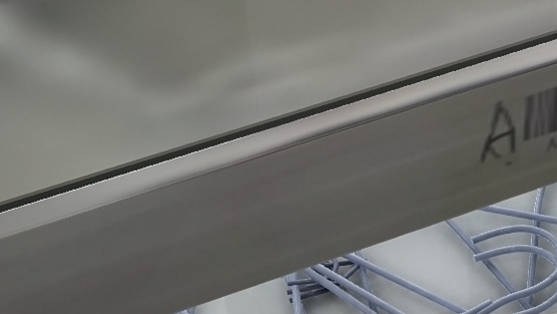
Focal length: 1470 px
distance from the lilac hanger at (481, 312) to the point at (488, 235) is roughly 2.7 inches
Taking depth into account, the point at (451, 230) and the point at (472, 241) are 1.7 inches apart.
The lilac hanger at (481, 312) has a depth from the camera of 37.4 inches.
The estimated depth of the point at (451, 230) from the camera is 40.8 inches.
The point at (521, 285) is at a depth of 39.1 inches.
The distance of the point at (490, 252) from the point at (252, 306) is about 6.4 inches.
The estimated depth of the point at (552, 202) from the camera is 41.2 inches.
The z-distance from the camera to the point at (252, 306) is 39.5 inches.
